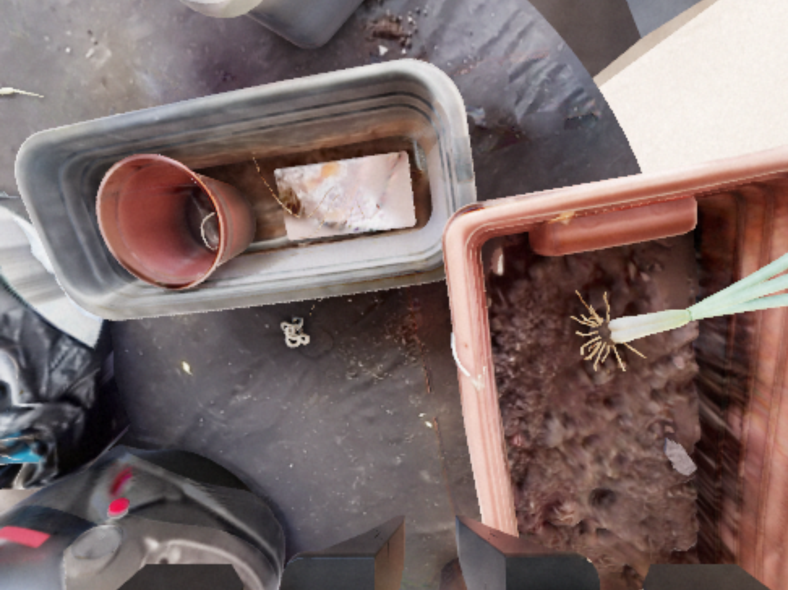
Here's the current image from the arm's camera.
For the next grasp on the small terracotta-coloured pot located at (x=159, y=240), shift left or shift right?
Left

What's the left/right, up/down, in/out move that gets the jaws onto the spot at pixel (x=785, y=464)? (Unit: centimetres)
Right by 22.5 cm / up by 1.4 cm / forward by 3.6 cm

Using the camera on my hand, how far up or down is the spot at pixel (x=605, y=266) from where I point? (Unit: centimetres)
Up by 14.3 cm

